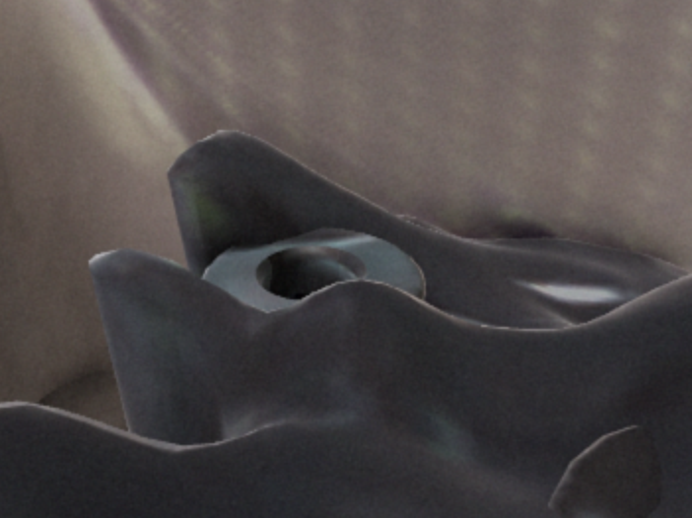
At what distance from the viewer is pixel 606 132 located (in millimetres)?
136

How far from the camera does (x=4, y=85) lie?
0.379ft

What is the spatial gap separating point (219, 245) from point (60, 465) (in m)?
0.058

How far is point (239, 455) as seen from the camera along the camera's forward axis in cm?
3.7

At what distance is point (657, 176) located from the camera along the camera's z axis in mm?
142

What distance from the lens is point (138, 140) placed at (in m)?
0.129

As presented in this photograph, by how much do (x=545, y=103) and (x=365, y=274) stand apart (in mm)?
84

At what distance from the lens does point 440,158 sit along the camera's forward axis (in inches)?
5.36

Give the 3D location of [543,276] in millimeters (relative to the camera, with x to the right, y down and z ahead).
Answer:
(43, 3, 122)

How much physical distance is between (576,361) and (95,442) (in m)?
0.050

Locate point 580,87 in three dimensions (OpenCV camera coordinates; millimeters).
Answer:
(57, -44, 131)

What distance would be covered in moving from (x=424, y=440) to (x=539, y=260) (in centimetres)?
8.8

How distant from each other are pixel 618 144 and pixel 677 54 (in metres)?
0.024

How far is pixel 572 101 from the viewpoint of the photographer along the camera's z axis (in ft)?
0.434

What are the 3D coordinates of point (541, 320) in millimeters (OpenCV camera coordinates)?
(35, 11, 102)

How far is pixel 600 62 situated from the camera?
0.129m

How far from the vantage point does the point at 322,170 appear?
5.34 inches
